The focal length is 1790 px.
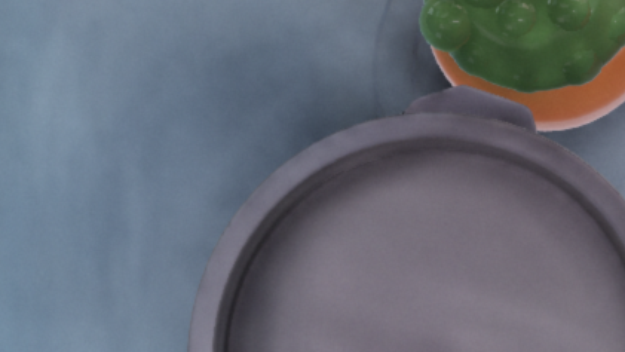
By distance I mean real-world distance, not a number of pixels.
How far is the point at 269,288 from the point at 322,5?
0.072 m

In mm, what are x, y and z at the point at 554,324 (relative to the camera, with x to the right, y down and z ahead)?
(32, 20, 236)

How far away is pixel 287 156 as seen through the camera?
0.298 m

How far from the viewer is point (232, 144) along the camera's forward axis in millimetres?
299

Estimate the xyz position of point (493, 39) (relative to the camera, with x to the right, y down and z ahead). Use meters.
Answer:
(0.025, -0.019, 0.250)

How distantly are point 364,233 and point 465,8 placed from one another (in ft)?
0.117

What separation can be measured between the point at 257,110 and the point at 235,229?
2.49 inches

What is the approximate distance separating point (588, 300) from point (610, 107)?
0.157 feet

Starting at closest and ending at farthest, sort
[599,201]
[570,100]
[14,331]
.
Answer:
[599,201] < [570,100] < [14,331]

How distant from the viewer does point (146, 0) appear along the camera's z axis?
11.95 inches

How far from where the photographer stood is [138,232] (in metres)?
0.300

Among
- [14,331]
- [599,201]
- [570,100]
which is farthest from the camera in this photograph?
[14,331]

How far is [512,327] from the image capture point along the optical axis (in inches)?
9.34

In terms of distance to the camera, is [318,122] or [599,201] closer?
[599,201]

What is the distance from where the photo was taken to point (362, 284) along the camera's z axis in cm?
24.1

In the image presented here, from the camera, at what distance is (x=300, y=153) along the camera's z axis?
9.38 inches

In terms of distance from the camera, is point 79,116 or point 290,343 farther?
point 79,116

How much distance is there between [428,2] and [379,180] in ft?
0.093

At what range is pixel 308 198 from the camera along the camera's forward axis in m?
0.243

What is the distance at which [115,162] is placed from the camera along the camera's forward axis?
0.301 metres

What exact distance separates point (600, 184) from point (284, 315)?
46 millimetres

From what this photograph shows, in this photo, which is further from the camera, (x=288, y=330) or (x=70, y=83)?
(x=70, y=83)

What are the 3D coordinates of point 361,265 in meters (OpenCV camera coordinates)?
(0.007, 0.012, 0.241)
